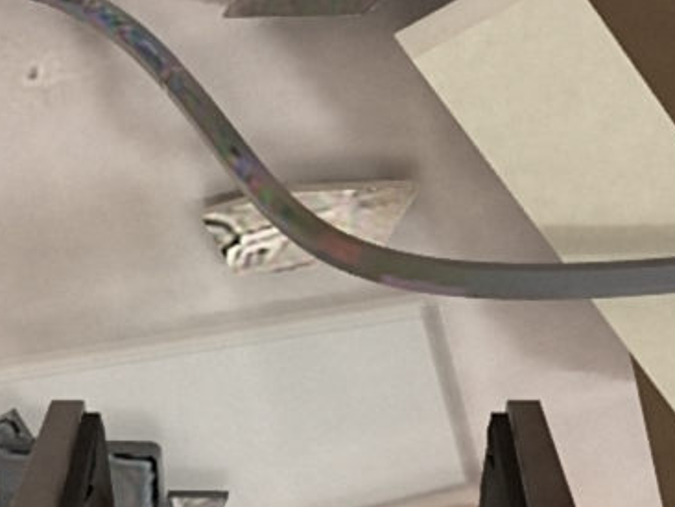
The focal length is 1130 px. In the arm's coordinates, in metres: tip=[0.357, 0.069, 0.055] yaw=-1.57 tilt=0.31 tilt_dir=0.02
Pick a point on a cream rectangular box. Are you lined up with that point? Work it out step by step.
Cream rectangular box: at (500, 70)
Where the gripper would land: (306, 286)
Error right in the picture ≈ 0.029 m
Error up in the picture ≈ 0.046 m
Picture right, in the arm's axes = (cos(yaw), sin(yaw)) = (cos(-1.57), sin(-1.57)) = (0.001, -1.000)
Picture up, in the arm's axes = (-sin(yaw), cos(yaw)) = (1.000, 0.001)
Move = error right × picture right + error up × picture up = 0.029 × (0.001, -1.000) + 0.046 × (1.000, 0.001) = (0.046, -0.029) m
New position = tip + move = (0.357, 0.069) + (0.046, -0.029) = (0.403, 0.040) m
Length of the move = √(0.046² + (-0.029)²) = 0.054 m
Lined up (within 0.02 m)? 0.054 ≥ 0.02, so no
